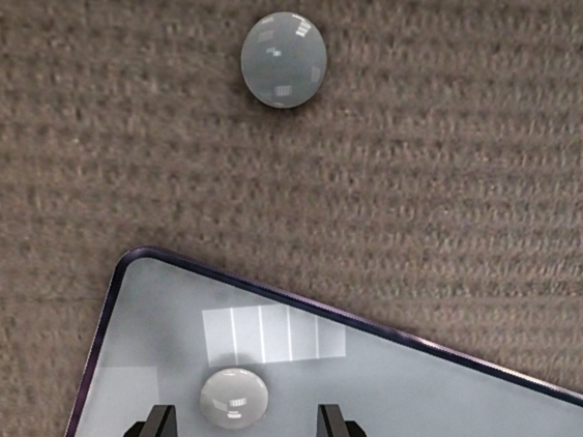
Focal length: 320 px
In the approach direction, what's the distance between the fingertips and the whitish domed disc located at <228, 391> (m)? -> 0.018
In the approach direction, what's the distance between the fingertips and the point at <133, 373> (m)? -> 0.027
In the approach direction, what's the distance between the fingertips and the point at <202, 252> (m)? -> 0.032
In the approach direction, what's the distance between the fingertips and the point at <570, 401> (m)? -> 0.031
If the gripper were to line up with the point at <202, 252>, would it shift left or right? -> left
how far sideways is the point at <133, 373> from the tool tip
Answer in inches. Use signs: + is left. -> 2.0
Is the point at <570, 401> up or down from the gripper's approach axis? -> down
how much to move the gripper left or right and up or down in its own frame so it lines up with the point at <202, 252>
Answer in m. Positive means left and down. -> (0.019, -0.058)
